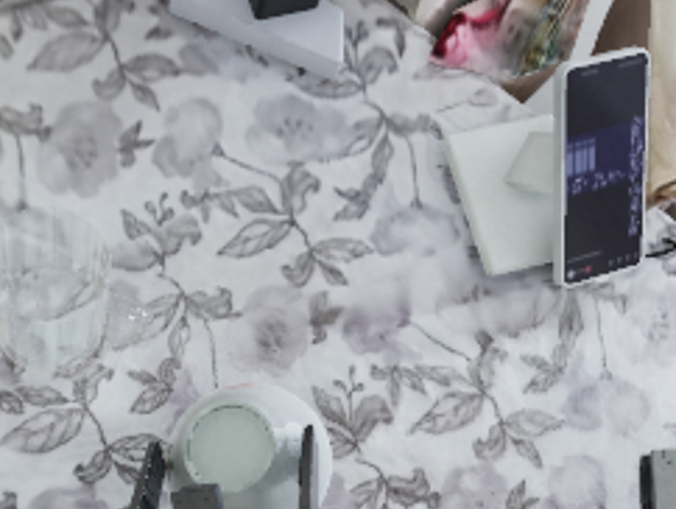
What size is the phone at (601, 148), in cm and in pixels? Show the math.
Real span ≈ 16.4 cm
Opposite edges: (601, 53), (601, 276)
Span in the image = 276 − 53 = 223 px
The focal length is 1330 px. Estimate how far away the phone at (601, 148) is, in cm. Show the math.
Depth = focal length × real span ÷ span in the image = 1330 × 16.4 ÷ 223 = 97.8 cm
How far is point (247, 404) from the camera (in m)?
0.85
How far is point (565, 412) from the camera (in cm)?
98.8
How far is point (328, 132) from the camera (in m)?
1.01
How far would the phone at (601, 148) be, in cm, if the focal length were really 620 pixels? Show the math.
Depth = focal length × real span ÷ span in the image = 620 × 16.4 ÷ 223 = 45.6 cm
